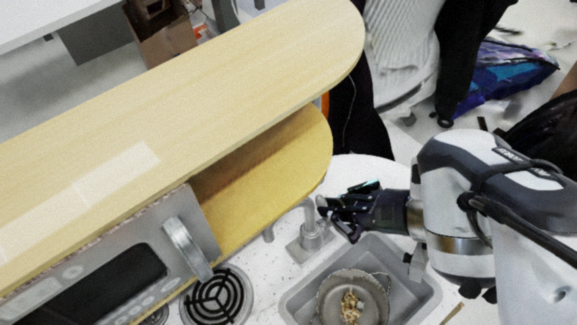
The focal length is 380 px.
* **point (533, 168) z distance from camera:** 12 inches
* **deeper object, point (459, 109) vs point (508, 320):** Point (459, 109)
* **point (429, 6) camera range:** 39 inches
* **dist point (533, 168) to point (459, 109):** 57 inches
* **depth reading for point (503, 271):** 10 inches
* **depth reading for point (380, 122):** 42 inches
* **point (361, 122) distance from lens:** 39 inches
